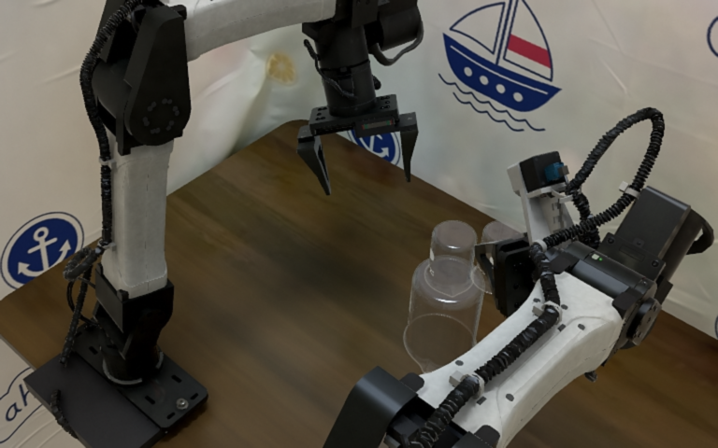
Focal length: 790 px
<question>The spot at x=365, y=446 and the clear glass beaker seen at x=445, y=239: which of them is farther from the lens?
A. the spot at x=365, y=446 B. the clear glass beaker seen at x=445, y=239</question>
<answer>B. the clear glass beaker seen at x=445, y=239</answer>
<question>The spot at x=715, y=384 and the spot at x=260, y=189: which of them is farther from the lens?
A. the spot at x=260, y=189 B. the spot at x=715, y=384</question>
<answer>A. the spot at x=260, y=189</answer>
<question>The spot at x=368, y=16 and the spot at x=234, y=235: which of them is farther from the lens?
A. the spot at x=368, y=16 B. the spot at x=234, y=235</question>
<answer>B. the spot at x=234, y=235</answer>
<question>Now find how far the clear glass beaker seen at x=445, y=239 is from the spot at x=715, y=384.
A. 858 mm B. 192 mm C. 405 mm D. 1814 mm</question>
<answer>C. 405 mm</answer>
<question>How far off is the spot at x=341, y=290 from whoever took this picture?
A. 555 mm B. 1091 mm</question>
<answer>B. 1091 mm</answer>
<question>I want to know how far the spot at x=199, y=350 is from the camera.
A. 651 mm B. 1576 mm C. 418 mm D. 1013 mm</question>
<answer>D. 1013 mm</answer>
